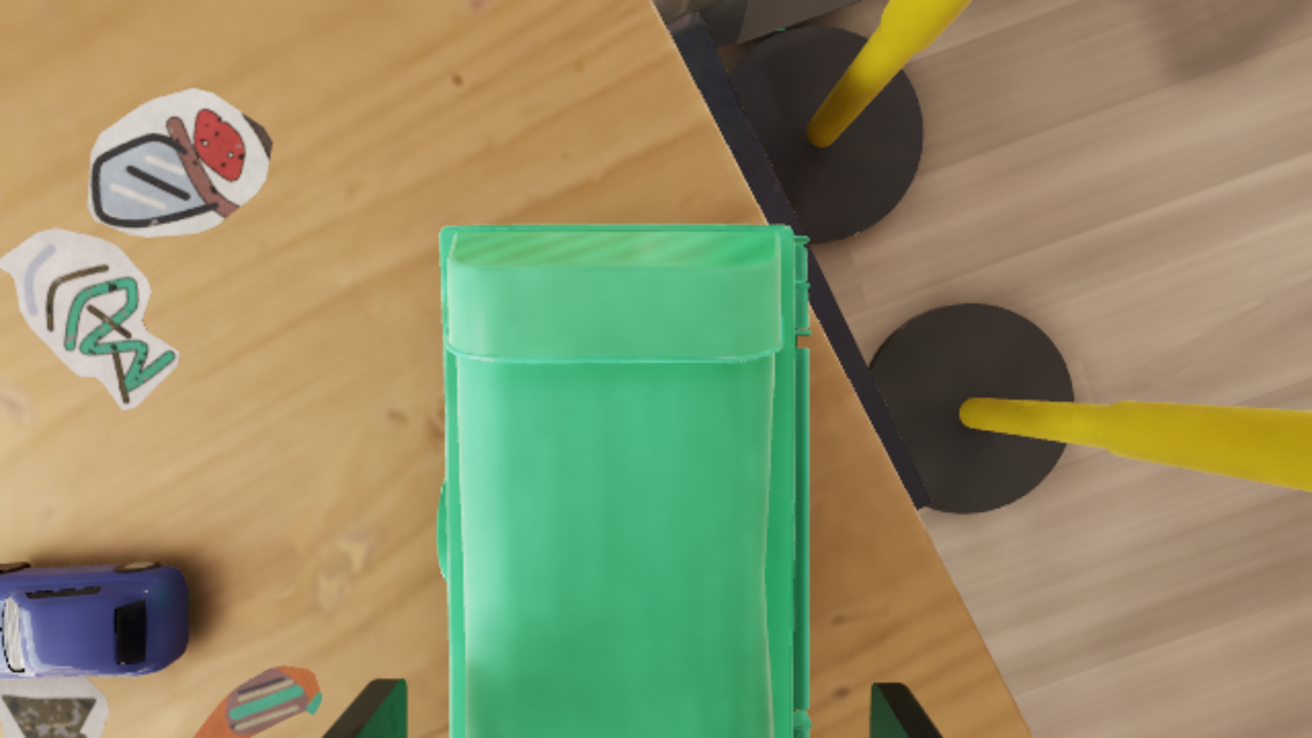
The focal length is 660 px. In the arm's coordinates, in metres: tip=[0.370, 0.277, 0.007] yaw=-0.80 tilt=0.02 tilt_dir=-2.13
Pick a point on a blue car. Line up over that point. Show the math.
Blue car: at (138, 640)
Going straight down, the gripper lands at: (641, 572)
Error right in the picture ≈ -0.149 m
Error up in the picture ≈ -0.016 m
Picture right, in the arm's axes = (cos(yaw), sin(yaw)) = (cos(-0.80), sin(-0.80)) = (0.697, -0.717)
Picture up, in the arm's axes = (-sin(yaw), cos(yaw)) = (0.717, 0.697)
Move = error right * picture right + error up * picture up = -0.149 * (0.697, -0.717) + (-0.016) * (0.717, 0.697) = (-0.115, 0.096) m
Target = tip + move = (0.370, 0.277) + (-0.115, 0.096) = (0.255, 0.373) m
Distance to move = sqrt((-0.115)^2 + 0.096^2) = 0.150 m
Lined up before moving (within 0.02 m)? 0.150 >= 0.02, so no
